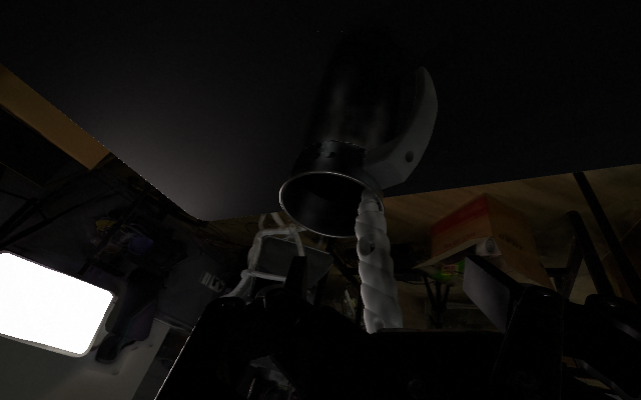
I'd like to know which is nearer the camera: the stick at (379, 311) or the surface at (303, 158).
Answer:
the stick at (379, 311)
Please estimate how far the surface at (201, 104) lies from the stick at (379, 311).
Answer:
roughly 445 millimeters
Guess how far the surface at (423, 363) is from the lens.
Answer:
roughly 74 millimeters
How far is the surface at (443, 48) from where the picture was taken?
Answer:
roughly 316 millimeters
Not the pixel distance, the real one: how far is the surface at (303, 158) from the surface at (615, 45)?
Answer:
roughly 347 millimeters
Is the surface at (283, 30) less than 500 millimeters away from where the picture was taken?
Answer:
yes
the depth at the surface at (615, 45)?
Answer:
roughly 280 millimeters
From the camera, how far is the surface at (182, 369)?
Answer:
roughly 70 millimeters
